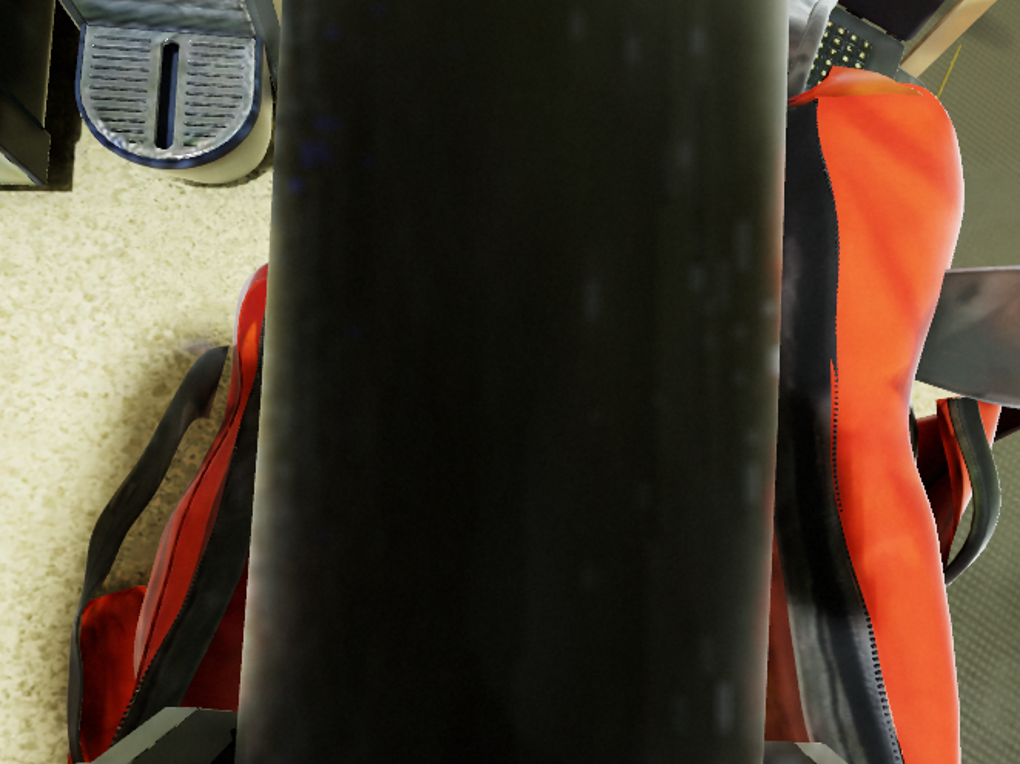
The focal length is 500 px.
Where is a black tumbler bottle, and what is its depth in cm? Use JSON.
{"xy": [589, 259], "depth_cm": 4.4}
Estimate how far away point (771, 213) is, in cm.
5.6
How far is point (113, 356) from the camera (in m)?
0.301
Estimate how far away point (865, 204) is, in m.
0.148
